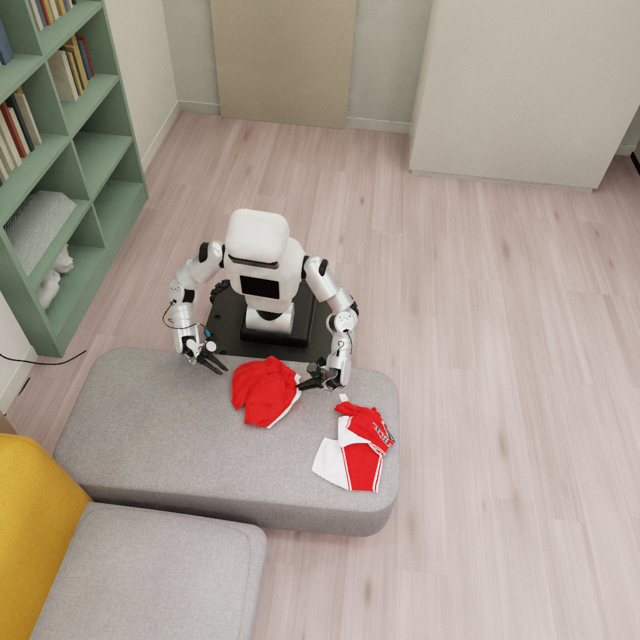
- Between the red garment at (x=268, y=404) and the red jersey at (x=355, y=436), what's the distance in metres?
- 0.31 metres
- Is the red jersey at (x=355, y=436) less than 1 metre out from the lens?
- No
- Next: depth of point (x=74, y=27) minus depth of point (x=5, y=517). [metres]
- 0.87 metres
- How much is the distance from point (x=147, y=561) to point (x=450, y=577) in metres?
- 1.04 metres
